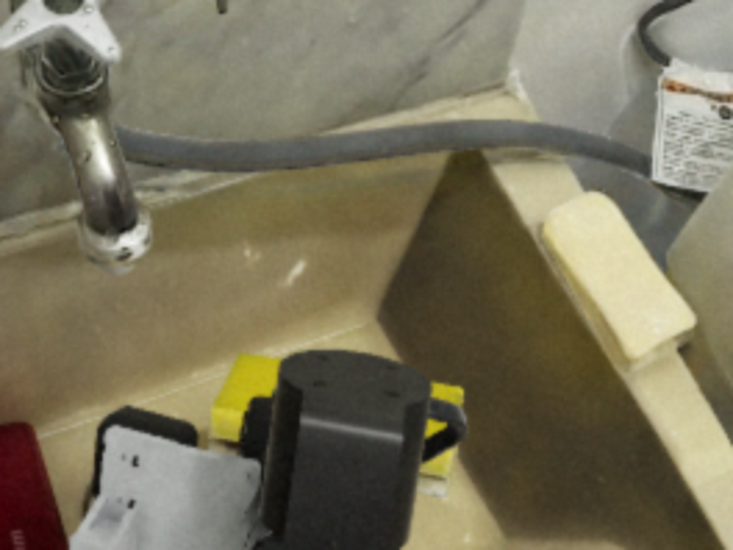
From the viewpoint of this photo, the grey hose located at (x=417, y=134) is 31.7 in away.
A straight line from the cream soap bar located at (x=623, y=320) to pixel (x=106, y=365) would be 12.2 in long.
From where the picture was taken, pixel (x=365, y=304) is about 39.8 in away.
Pixel (x=470, y=415) appears at a camera distance of 37.4 in.
The distance from the camera to pixel (x=356, y=484) is 22.1 in.
Measured in 3D, the distance from pixel (x=104, y=254) to pixel (x=356, y=484) is 4.6 in.
A string stretched from the grey hose located at (x=417, y=134) to pixel (x=365, y=304) would measure 8.9 in.
As for pixel (x=240, y=243) and pixel (x=104, y=254), the farther away is pixel (x=240, y=243).
